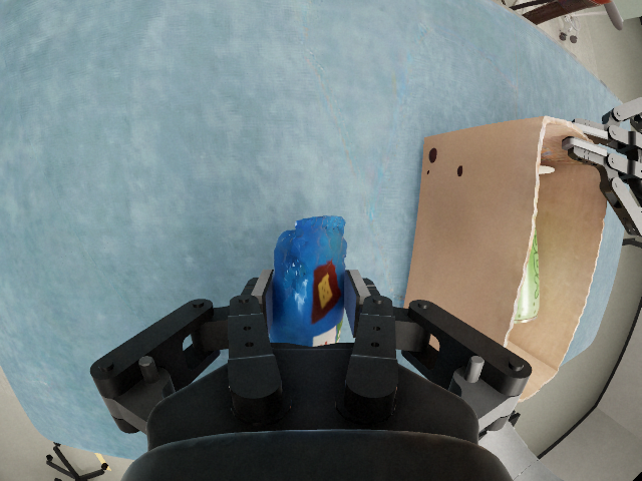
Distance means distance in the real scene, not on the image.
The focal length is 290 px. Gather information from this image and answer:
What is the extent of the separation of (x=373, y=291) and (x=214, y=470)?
0.121m

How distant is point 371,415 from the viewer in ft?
0.178

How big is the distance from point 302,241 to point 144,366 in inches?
3.12

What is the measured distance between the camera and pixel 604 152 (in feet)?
0.444

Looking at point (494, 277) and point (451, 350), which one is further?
point (494, 277)

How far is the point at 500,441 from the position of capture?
0.436m

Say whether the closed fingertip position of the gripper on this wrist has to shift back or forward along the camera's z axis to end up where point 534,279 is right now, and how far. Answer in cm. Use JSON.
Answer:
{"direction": "forward", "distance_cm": 7.6}

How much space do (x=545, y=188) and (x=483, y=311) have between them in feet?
0.555

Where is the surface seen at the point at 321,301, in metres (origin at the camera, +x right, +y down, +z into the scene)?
(0.000, 0.030, 0.140)

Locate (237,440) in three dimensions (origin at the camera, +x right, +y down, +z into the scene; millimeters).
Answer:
(-9, 23, 26)

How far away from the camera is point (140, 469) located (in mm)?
23

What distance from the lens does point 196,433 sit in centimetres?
4.8

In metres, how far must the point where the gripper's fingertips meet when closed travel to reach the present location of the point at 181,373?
0.084

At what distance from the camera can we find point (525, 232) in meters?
0.147

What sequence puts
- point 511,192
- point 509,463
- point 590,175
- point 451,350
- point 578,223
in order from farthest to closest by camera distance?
point 509,463 → point 578,223 → point 590,175 → point 511,192 → point 451,350

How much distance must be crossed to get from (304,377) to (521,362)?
0.065m

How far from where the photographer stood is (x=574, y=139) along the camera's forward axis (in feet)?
0.483

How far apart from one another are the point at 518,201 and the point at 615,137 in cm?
12.1

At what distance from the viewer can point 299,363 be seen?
7.7 centimetres

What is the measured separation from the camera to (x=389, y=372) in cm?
6.1

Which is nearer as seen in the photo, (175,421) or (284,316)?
(175,421)

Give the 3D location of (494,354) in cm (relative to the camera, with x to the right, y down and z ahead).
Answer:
(5.5, 3.6, 7.4)

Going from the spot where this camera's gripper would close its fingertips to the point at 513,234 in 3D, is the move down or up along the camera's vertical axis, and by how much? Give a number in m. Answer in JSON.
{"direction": "up", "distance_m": 0.030}

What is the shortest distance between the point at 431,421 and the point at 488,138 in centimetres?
20.2

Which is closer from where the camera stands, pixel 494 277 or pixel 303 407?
pixel 303 407

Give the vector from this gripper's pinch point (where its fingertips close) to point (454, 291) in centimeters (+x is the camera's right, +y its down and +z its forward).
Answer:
(11.9, 1.6, 6.8)

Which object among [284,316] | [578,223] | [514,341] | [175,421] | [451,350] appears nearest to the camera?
[175,421]
